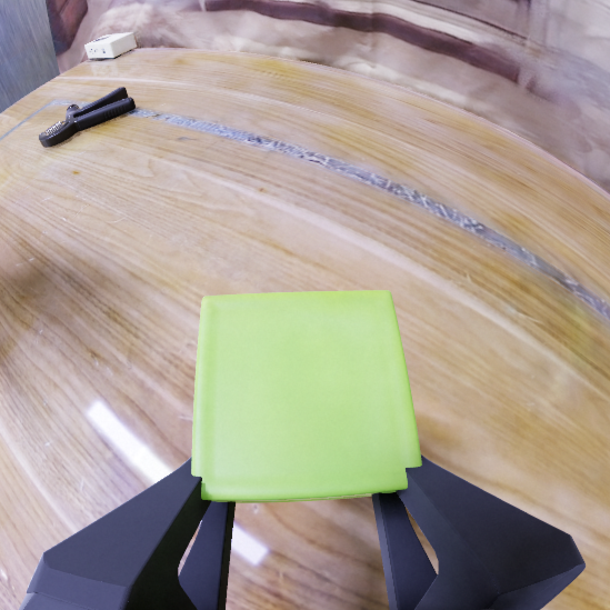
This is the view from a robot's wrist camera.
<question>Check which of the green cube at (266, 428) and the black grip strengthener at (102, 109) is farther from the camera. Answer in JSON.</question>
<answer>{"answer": "black grip strengthener"}</answer>
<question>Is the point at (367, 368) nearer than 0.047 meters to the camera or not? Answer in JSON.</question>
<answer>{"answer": false}</answer>
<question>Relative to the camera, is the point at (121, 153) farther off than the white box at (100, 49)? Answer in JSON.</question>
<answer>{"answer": false}</answer>
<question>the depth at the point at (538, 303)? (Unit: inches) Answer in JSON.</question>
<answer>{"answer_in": 9.8}</answer>
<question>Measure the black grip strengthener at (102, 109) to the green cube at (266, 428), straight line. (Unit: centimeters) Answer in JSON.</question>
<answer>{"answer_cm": 52.1}</answer>
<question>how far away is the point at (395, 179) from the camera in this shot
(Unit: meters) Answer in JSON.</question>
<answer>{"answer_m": 0.323}</answer>
